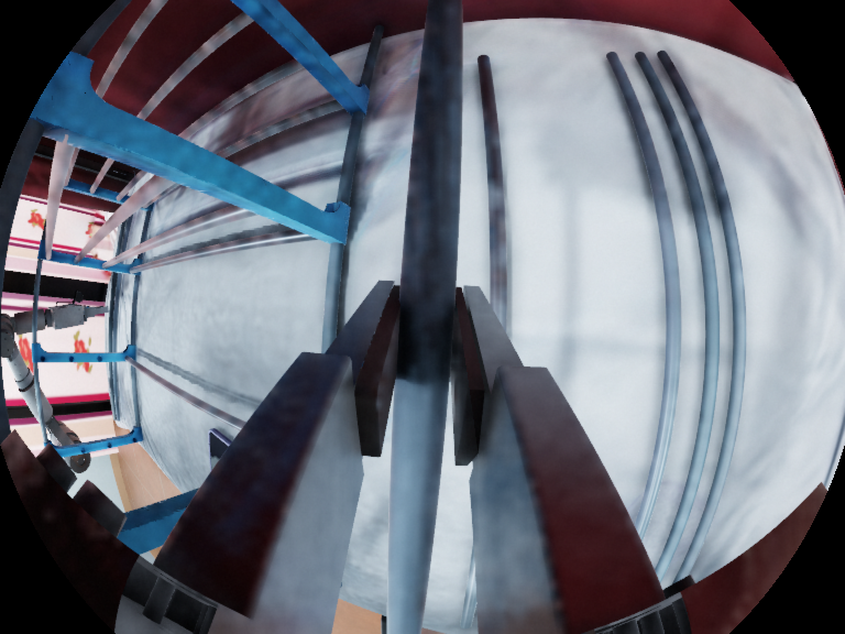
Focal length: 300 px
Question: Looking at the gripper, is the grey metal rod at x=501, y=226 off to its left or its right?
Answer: right

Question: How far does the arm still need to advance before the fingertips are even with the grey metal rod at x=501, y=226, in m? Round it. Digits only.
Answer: 0.14

